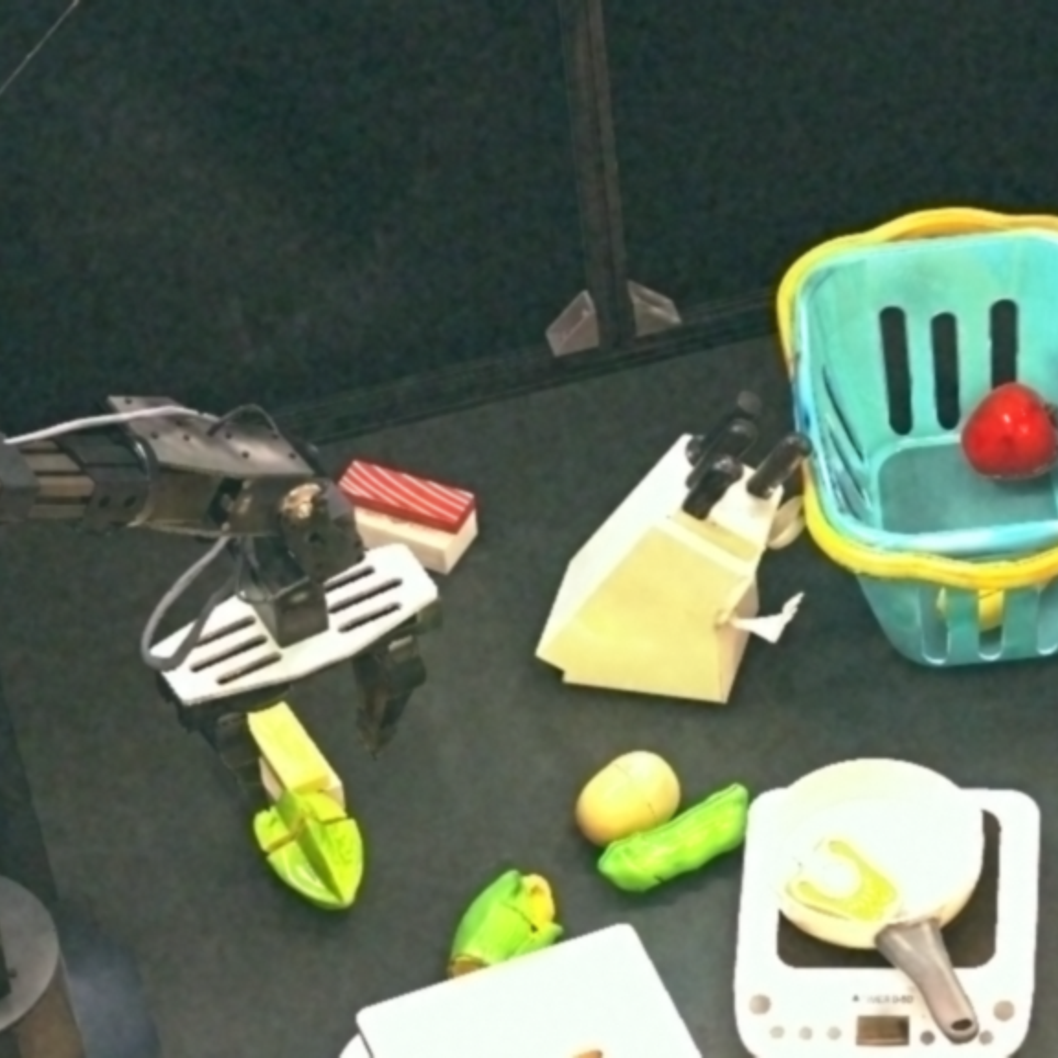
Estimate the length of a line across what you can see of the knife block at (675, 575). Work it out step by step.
Physical span ≈ 10.2 cm
Edges: (584, 543), (758, 604)
Span in the image = √((758 − 584)² + (604 − 543)²) = 184 px
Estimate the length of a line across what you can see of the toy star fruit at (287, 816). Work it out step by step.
Physical span ≈ 4.5 cm
Edges: (255, 831), (330, 798)
Span in the image = √((330 − 255)² + (831 − 798)²) = 82 px
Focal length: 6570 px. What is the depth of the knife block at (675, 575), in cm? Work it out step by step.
Depth = focal length × physical span / span in the image = 6570 × 10.2 / 184 = 364.2 cm
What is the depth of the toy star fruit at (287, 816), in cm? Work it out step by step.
Depth = focal length × physical span / span in the image = 6570 × 4.5 / 82 = 360.5 cm
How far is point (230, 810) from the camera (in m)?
3.569
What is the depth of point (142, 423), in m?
3.257
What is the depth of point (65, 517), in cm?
320.1
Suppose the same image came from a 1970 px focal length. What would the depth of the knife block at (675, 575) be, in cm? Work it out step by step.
Depth = focal length × physical span / span in the image = 1970 × 10.2 / 184 = 109.2 cm
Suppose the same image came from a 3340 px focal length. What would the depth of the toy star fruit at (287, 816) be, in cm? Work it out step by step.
Depth = focal length × physical span / span in the image = 3340 × 4.5 / 82 = 183.3 cm
